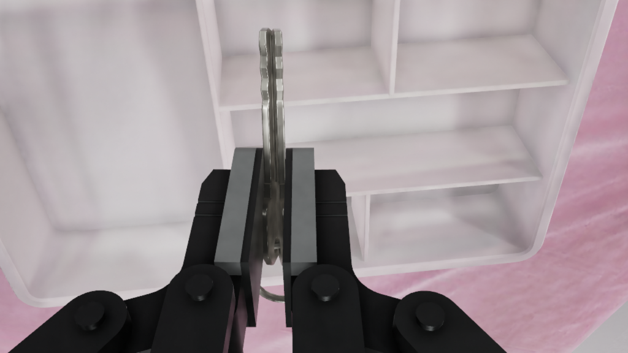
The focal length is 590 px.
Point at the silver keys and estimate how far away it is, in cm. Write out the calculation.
Position in the image: (272, 141)
Opposite edges: (270, 30), (275, 261)
Apparent size = √((275 − 270)² + (261 − 30)²) = 231 px
True size ≈ 5.7 cm
Distance from the camera = focal length × true size / apparent size = 590 × 5.7 / 231 = 14.6 cm
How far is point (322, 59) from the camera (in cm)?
21.5
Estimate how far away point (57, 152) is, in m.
0.240
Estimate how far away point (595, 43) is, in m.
0.186
